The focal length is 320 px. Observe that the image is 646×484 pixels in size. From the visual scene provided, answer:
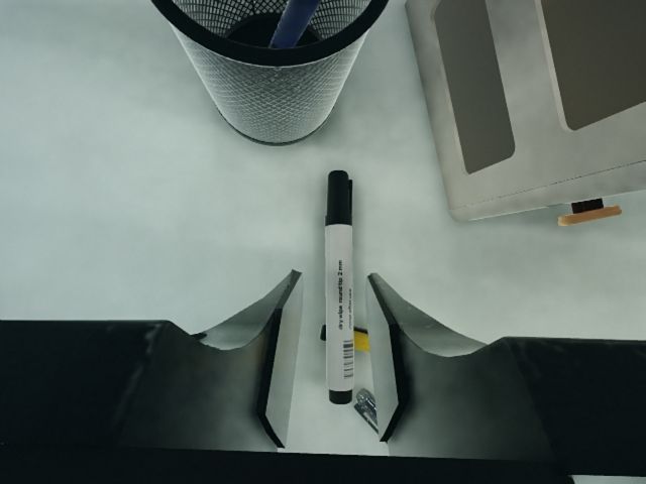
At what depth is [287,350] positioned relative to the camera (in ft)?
0.353

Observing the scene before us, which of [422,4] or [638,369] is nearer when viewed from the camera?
[638,369]

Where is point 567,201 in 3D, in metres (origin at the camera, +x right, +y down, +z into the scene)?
(0.097, -0.016, 0.129)

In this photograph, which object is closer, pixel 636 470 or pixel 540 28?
pixel 636 470

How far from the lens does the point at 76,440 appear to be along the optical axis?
2.8 centimetres

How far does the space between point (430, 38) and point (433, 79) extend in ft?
0.073

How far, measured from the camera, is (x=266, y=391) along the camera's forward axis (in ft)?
0.265

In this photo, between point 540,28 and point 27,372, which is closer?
point 27,372

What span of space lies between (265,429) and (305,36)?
213mm

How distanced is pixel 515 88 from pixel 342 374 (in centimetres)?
15.7

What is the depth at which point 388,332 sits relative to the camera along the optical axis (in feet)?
0.293

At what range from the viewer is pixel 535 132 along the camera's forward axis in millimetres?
133

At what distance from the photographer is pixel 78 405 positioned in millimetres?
30

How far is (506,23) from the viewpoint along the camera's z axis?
13.7 centimetres

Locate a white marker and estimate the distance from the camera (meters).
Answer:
(337, 276), 0.178 meters

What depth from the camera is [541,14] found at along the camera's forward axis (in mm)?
122

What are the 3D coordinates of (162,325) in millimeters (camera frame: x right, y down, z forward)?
(-17, 9, 35)

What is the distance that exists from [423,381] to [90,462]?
0.056 meters
